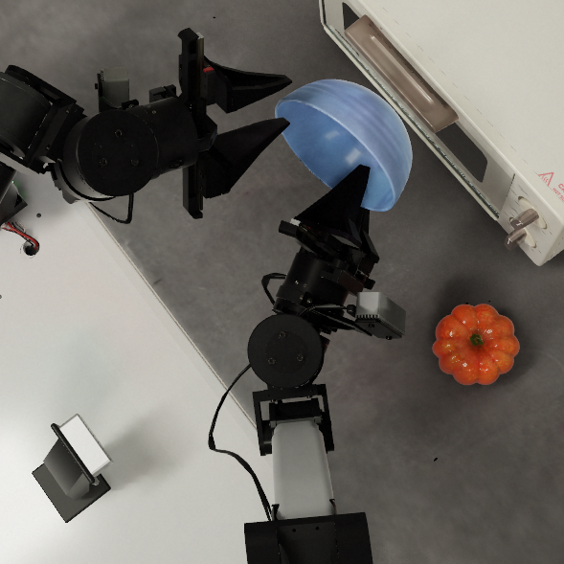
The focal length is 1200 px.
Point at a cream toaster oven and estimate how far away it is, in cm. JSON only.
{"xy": [483, 13], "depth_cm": 113.2}
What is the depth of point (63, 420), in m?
1.295
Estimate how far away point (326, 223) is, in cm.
108.0
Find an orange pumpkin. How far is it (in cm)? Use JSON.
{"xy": [478, 336], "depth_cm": 119.1}
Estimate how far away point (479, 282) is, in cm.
126.3
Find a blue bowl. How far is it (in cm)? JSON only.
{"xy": [344, 117], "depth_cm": 98.1}
